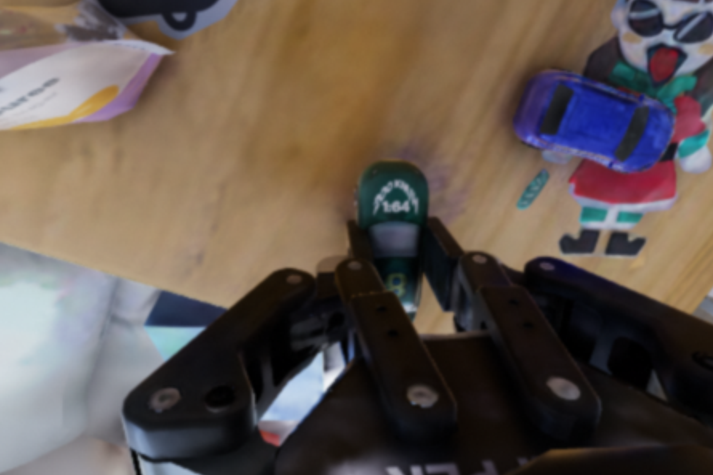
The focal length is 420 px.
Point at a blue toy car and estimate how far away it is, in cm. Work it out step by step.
Position in the image: (627, 140)
Edge pixels: (520, 99), (667, 147)
Span in pixels = sqrt((667 - 520)**2 + (147 - 99)**2) = 155 px
True span ~ 6.8 cm
Distance from the camera = focal length * true span / span in pixels = 420 * 6.8 / 155 = 18.4 cm
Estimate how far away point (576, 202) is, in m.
0.206
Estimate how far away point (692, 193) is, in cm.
21.3
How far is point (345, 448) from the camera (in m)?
0.070
